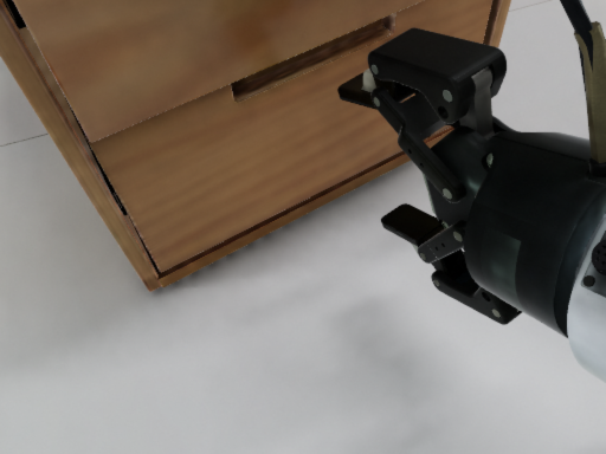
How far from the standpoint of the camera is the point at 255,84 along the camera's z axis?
348mm

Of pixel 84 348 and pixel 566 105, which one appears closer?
pixel 84 348

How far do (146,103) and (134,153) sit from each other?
0.042 meters

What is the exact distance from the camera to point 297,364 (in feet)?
1.280

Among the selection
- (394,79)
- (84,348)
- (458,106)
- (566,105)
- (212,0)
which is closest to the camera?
(458,106)

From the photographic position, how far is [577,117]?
0.510 metres

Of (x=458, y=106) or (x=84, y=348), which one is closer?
(x=458, y=106)

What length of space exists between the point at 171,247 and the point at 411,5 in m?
0.238

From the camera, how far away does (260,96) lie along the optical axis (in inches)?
13.69

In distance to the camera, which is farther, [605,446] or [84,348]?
[84,348]

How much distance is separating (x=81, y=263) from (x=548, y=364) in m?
0.371

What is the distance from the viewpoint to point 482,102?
0.720 feet

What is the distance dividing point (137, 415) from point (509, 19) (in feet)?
1.801

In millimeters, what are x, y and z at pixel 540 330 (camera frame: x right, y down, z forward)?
(172, 75, 393)

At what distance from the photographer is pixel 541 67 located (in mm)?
553

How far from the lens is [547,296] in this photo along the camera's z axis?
0.189 metres

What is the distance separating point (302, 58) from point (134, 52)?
12.3 cm

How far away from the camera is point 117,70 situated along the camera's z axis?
0.895 feet

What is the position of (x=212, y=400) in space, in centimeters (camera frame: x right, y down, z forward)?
(-6.4, 12.2, 37.9)

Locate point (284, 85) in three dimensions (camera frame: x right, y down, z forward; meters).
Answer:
(-0.012, -0.092, 0.352)

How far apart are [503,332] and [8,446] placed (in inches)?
14.01

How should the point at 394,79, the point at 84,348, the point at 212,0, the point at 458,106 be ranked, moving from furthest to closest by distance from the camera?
1. the point at 84,348
2. the point at 212,0
3. the point at 394,79
4. the point at 458,106

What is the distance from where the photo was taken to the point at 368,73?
10.53 inches
